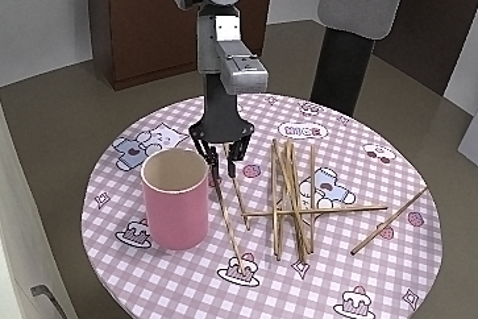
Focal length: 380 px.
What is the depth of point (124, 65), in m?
1.997
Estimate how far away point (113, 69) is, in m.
1.985
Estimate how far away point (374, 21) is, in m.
0.801
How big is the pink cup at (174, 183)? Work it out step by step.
Physical span ≈ 13.5 cm
Edges: (173, 147), (176, 250)
Span in pixels = √((176 − 173)² + (250 − 147)²) = 103 px
